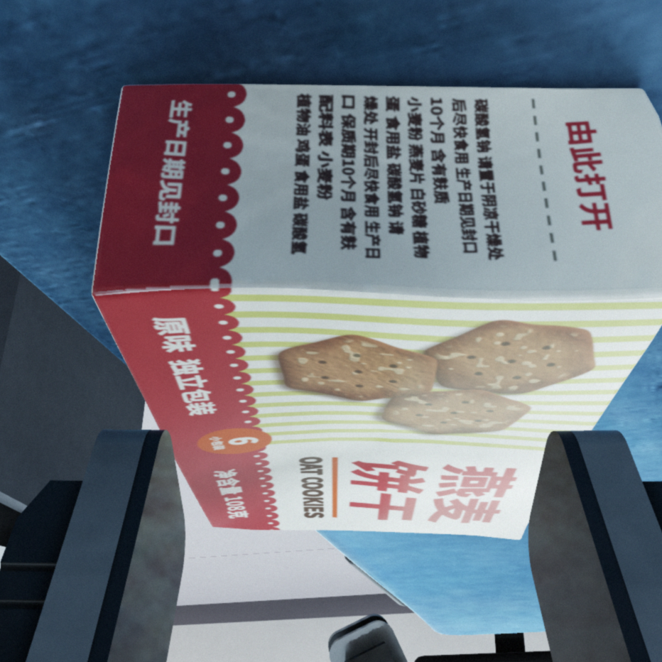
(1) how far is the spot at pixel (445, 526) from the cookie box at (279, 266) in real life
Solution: 14.8 centimeters
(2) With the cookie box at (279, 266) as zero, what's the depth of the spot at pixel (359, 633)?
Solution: 12.9 centimeters
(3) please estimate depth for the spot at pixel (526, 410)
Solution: 18.9 centimeters
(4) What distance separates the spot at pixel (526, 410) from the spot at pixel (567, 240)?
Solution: 5.2 centimeters
